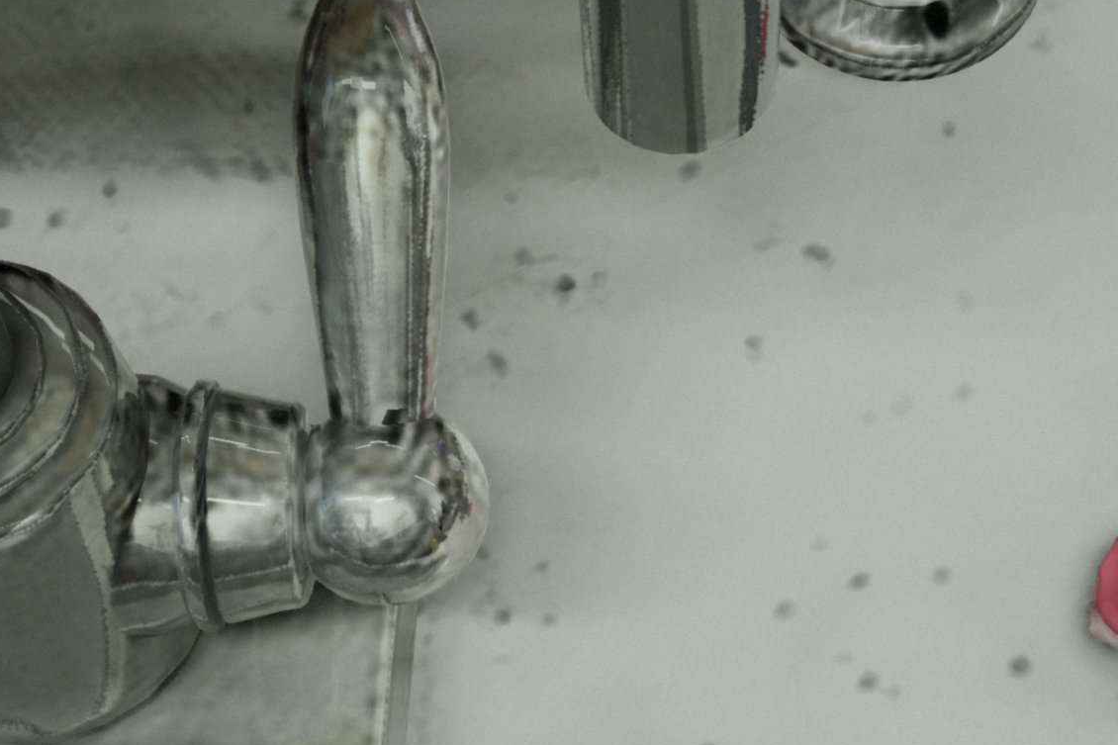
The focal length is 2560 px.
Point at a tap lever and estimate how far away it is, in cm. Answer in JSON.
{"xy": [391, 531], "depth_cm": 29.6}
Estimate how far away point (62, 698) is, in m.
0.308
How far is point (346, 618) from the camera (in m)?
0.326
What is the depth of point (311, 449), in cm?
30.2
